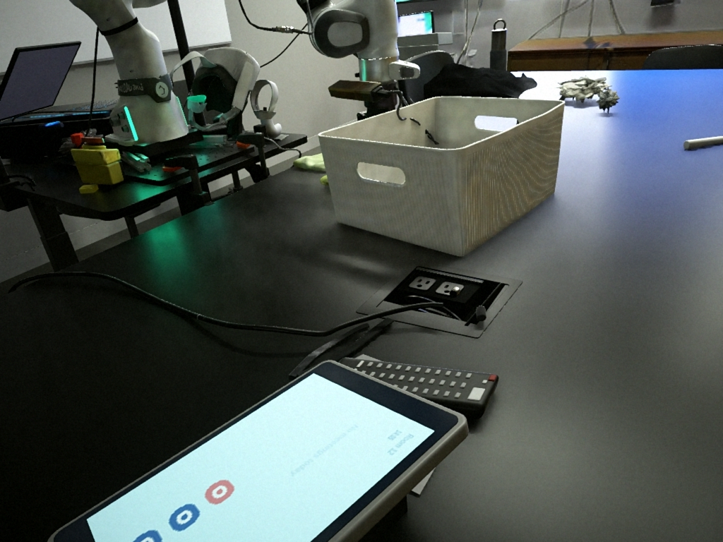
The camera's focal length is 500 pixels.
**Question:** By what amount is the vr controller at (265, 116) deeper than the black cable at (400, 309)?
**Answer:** Estimated 0.740 metres.

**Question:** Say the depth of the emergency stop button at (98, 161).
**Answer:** Maybe 1.055 metres.

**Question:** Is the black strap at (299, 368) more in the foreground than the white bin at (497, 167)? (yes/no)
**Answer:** Yes.

